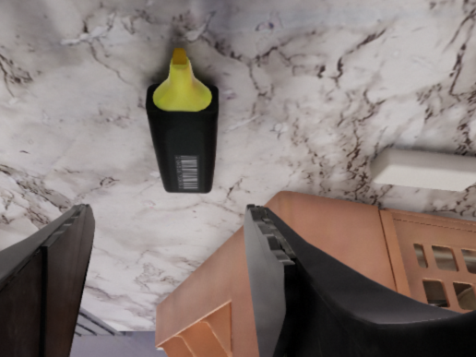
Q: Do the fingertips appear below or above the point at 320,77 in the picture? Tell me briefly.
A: The fingertips appear below the point at 320,77 in the picture.
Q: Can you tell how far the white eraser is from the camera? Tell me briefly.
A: Approximately 20.4 cm.
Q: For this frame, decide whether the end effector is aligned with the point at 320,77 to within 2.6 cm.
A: Nope
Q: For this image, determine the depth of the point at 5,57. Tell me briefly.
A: Depth: 16.2 cm.
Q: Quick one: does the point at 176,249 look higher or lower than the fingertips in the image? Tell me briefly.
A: The point at 176,249 is lower in the image.
